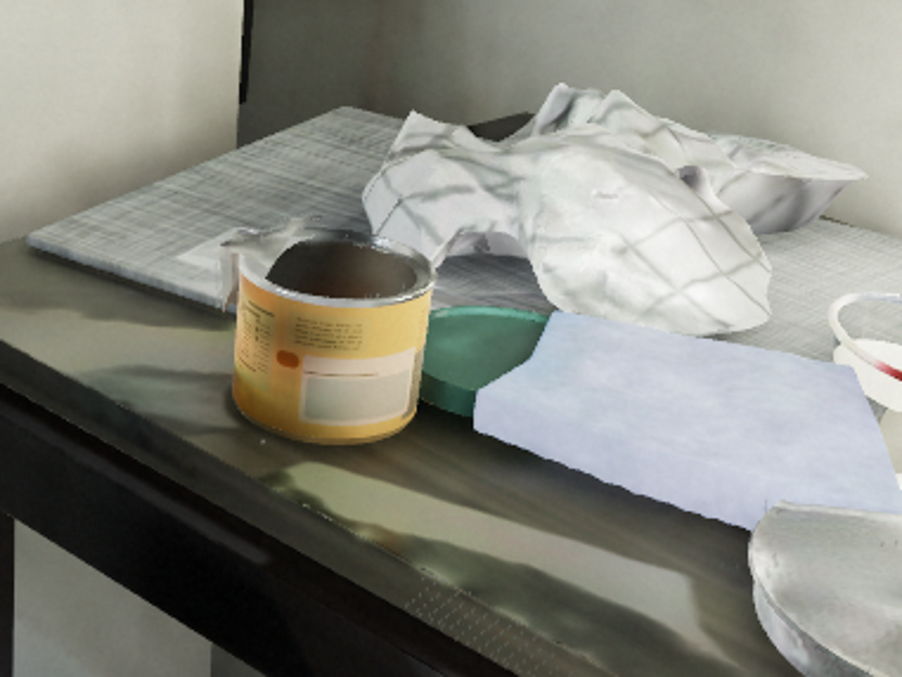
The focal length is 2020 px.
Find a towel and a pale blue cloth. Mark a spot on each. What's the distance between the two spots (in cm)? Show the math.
Towel: at (576, 181), depth ~ 101.8 cm
Pale blue cloth: at (727, 405), depth ~ 86.4 cm
Difference across the image ~ 11.9 cm
Depth difference = 101.8 - 86.4 = 15.4 cm
Straight-line distance = sqrt(difference across the image**2 + depth difference**2) = sqrt(11.9**2 + 15.4**2) = 19.5 cm
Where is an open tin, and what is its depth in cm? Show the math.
Pixel: (301, 365)
Opposite edges: (236, 317), (423, 344)
Size in pixels = sqrt((423 - 236)**2 + (344 - 317)**2) = 189 px
Real size ~ 8.0 cm
Depth = focal length * real size / size in pixels = 2020 * 8.0 / 189 = 85.5 cm
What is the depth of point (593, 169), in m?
1.024
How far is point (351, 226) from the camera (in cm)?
108.2
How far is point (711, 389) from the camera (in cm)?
88.0
